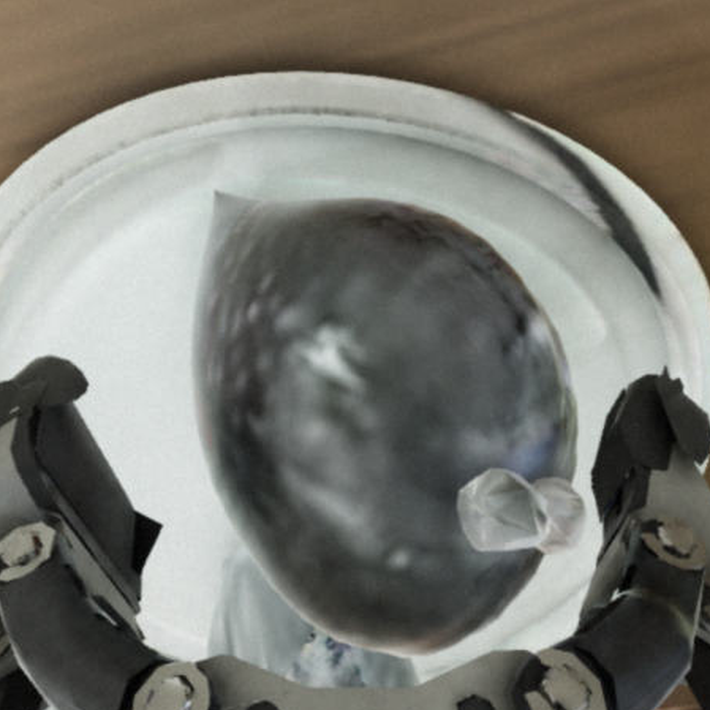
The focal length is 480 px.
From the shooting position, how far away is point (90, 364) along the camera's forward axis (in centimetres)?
17.8

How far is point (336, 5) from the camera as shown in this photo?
0.453 ft

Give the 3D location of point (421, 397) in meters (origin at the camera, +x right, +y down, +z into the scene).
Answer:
(0.009, 0.006, 0.064)

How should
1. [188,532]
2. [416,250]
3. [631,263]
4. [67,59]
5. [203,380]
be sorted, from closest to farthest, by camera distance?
[416,250] → [203,380] → [67,59] → [631,263] → [188,532]

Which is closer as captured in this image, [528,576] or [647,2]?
[528,576]

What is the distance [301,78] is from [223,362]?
0.093 meters

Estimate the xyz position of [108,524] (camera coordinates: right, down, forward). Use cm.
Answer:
(-5.4, 3.7, 10.3)

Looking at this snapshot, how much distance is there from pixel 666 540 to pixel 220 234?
103 millimetres

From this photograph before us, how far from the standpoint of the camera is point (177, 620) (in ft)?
0.792

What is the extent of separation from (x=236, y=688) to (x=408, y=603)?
26 mm

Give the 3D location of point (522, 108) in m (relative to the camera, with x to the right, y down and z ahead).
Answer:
(0.053, -0.079, 0.153)

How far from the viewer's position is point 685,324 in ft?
0.563

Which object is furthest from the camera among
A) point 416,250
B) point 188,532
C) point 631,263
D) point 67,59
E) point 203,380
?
point 188,532

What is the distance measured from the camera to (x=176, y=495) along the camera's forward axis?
0.206 metres

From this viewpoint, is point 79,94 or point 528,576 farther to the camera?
point 79,94

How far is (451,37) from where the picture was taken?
14.3 cm

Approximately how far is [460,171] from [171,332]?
11.6 centimetres

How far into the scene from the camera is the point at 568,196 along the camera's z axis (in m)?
0.154

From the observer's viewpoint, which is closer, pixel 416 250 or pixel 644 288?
pixel 416 250

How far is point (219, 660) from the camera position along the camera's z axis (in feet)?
0.209

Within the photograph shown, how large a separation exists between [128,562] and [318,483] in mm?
69

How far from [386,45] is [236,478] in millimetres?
134

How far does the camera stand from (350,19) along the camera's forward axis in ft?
0.459
